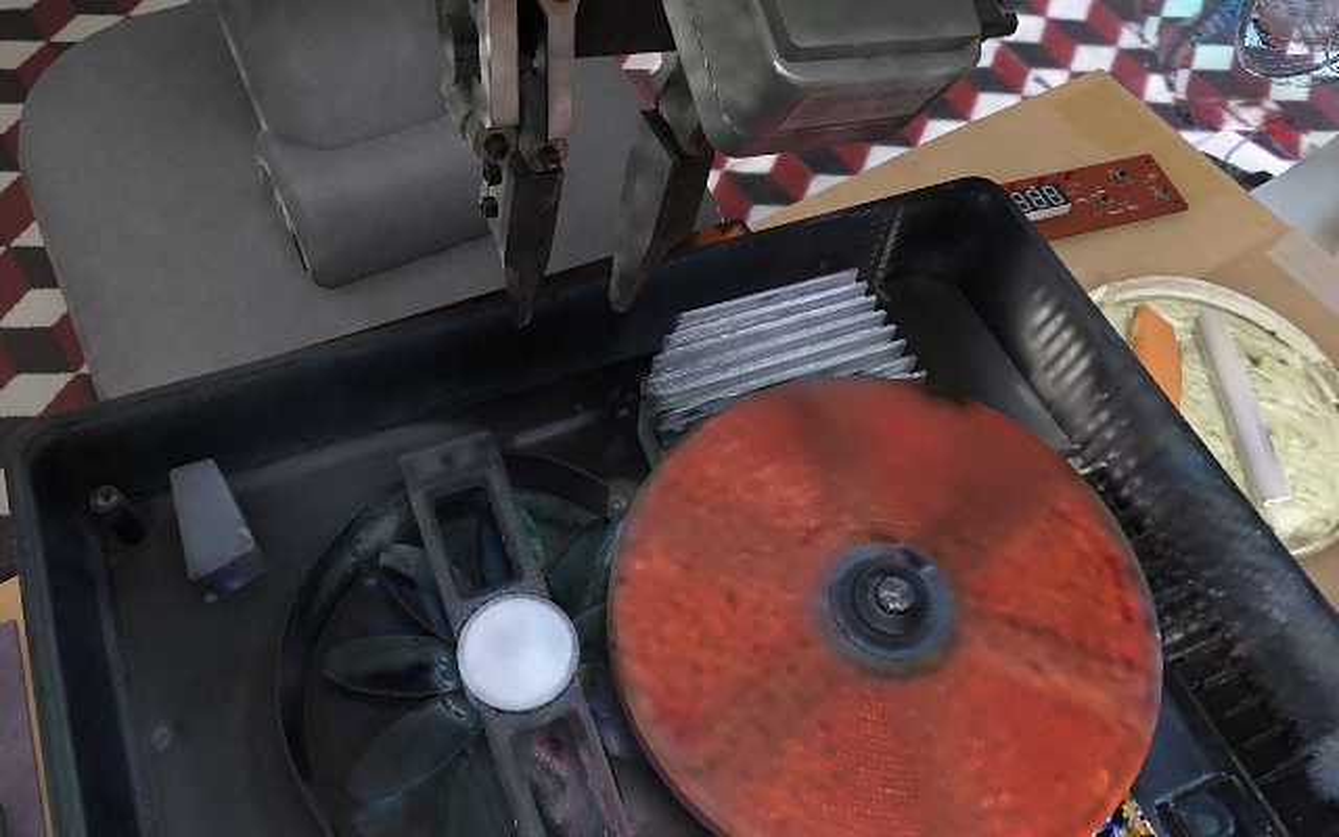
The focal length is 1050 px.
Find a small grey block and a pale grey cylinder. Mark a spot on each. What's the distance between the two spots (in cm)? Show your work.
Small grey block: at (224, 532), depth: about 32.1 cm
Pale grey cylinder: at (1268, 484), depth: about 45.8 cm
Difference across the image: about 39.5 cm
Depth difference = 45.8 - 32.1 = 13.7 cm
Distance = sqrt(difference across the image^2 + depth difference^2) = sqrt(39.5^2 + 13.7^2) = 41.8 cm
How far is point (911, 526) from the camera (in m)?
0.32
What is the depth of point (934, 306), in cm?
41.8
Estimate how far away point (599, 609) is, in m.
0.32
